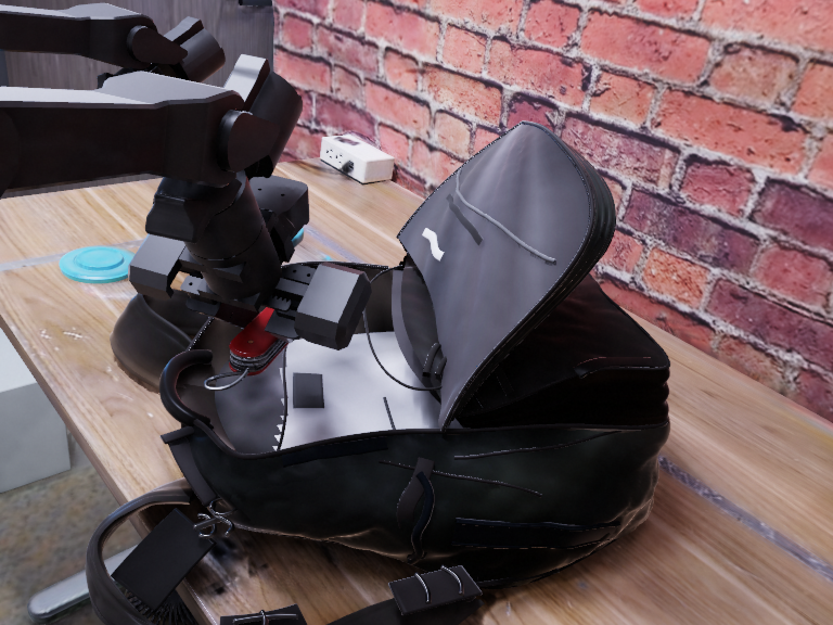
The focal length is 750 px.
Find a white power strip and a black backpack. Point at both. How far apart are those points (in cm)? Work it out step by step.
White power strip: pixel (335, 151), depth ~ 142.5 cm
Black backpack: pixel (549, 457), depth ~ 61.6 cm
Difference across the image ~ 49.8 cm
Depth difference = 142.5 - 61.6 = 80.9 cm
Total distance = sqrt(difference across the image**2 + depth difference**2) = sqrt(49.8**2 + 80.9**2) = 95.0 cm
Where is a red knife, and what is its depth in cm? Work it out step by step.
Pixel: (255, 347)
Edge pixels: (231, 340), (262, 372)
Size in pixels = sqrt((262 - 231)**2 + (372 - 340)**2) = 45 px
Real size ~ 3.6 cm
Depth = focal length * real size / size in pixels = 750 * 3.6 / 45 = 60.0 cm
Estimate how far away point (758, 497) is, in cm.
78.0
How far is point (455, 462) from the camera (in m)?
0.612
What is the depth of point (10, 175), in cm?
28.1
